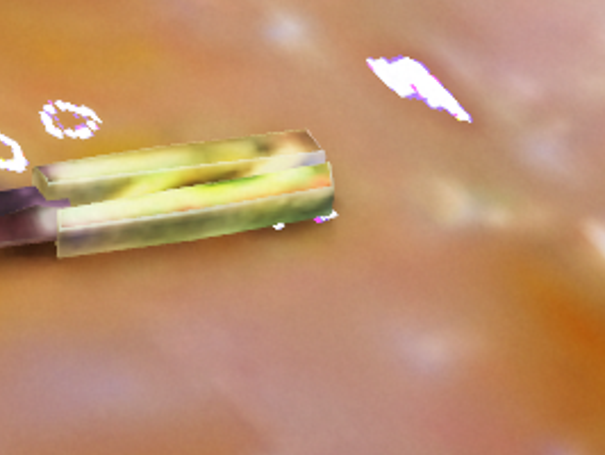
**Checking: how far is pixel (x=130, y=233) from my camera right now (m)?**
Approx. 1.29 metres.

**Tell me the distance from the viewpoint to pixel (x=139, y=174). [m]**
Approx. 1.31 metres.

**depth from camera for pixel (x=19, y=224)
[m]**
Approx. 1.29 metres.

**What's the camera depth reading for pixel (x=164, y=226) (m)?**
Approx. 1.30 metres.

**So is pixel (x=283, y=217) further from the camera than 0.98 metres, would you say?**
Yes.

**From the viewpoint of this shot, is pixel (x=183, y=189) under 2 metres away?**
Yes.

